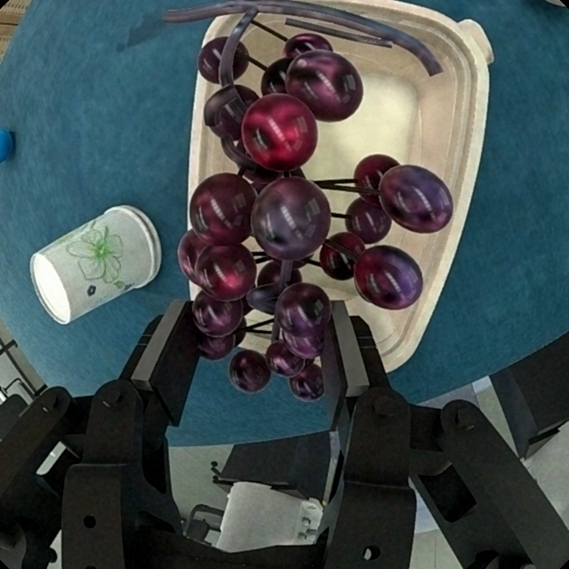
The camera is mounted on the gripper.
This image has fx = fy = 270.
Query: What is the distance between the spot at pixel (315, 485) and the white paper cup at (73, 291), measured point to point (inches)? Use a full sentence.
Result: A string stretched from the spot at pixel (315, 485) to the white paper cup at (73, 291) would measure 19.0 inches.
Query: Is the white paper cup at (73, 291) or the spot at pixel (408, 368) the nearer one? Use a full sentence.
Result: Between the spot at pixel (408, 368) and the white paper cup at (73, 291), the nearer to the camera turns out to be the white paper cup at (73, 291).
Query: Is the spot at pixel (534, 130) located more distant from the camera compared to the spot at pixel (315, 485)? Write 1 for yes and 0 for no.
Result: 0
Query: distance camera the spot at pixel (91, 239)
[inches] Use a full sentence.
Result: From the viewpoint of this photo, the spot at pixel (91, 239) is 5.9 inches away.
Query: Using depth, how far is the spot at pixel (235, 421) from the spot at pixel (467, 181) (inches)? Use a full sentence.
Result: The segment joining the spot at pixel (235, 421) and the spot at pixel (467, 181) has a length of 12.1 inches.
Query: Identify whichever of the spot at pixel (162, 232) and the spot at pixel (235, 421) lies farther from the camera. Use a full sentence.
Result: Given the spot at pixel (162, 232) and the spot at pixel (235, 421), the farther one from the lens is the spot at pixel (235, 421).
